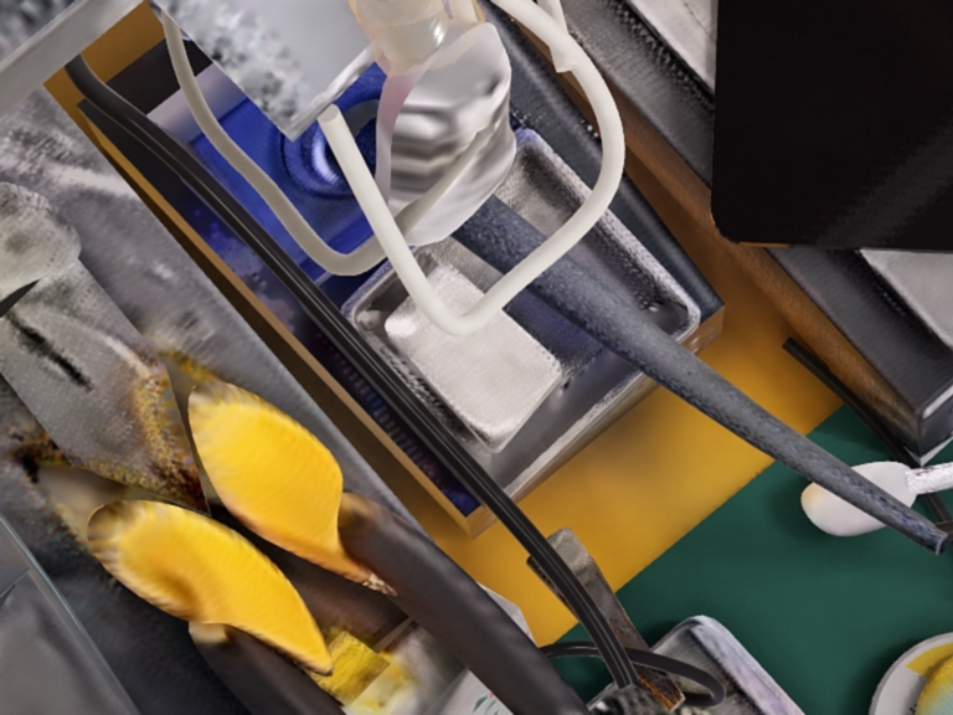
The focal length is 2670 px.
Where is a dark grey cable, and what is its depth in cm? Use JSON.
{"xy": [642, 346], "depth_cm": 56.0}
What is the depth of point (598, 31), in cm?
67.2
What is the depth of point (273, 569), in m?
0.54
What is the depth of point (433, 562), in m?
0.54
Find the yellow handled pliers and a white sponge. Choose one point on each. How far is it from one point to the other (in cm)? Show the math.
Yellow handled pliers: pixel (123, 397), depth ≈ 54.7 cm
White sponge: pixel (511, 375), depth ≈ 63.1 cm
Difference in the image plane ≈ 7.6 cm
Depth difference = 63.1 - 54.7 = 8.4 cm
Straight-line distance = √(difference in the image plane² + depth difference²) = √(7.6² + 8.4²) = 11.3 cm
